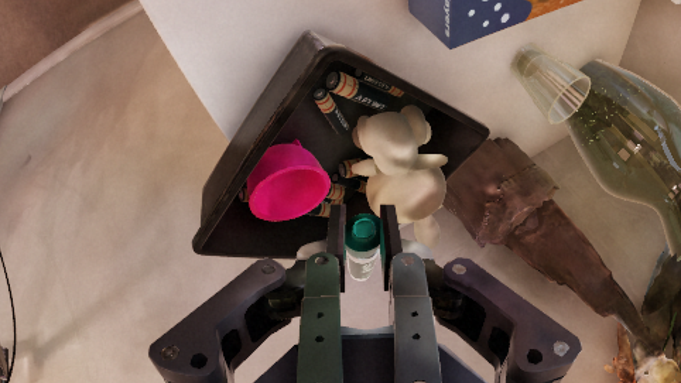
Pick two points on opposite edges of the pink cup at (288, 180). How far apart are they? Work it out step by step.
Physical size ≈ 5.7 cm
Endpoints: (255, 214), (313, 156)
Apparent size = sqrt((313 - 255)^2 + (214 - 156)^2) = 82 px
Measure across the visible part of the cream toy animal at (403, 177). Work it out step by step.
Physical size ≈ 6.5 cm
Endpoints: (367, 197), (445, 156)
Apparent size = sqrt((445 - 367)^2 + (197 - 156)^2) = 88 px
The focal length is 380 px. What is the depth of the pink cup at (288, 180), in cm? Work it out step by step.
Depth = focal length * physical size / apparent size = 380 * 5.7 / 82 = 26.4 cm
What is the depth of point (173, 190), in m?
0.564
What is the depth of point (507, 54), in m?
0.308
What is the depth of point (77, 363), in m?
0.396
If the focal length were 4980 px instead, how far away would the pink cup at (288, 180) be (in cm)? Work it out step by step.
Depth = focal length * physical size / apparent size = 4980 * 5.7 / 82 = 346.2 cm
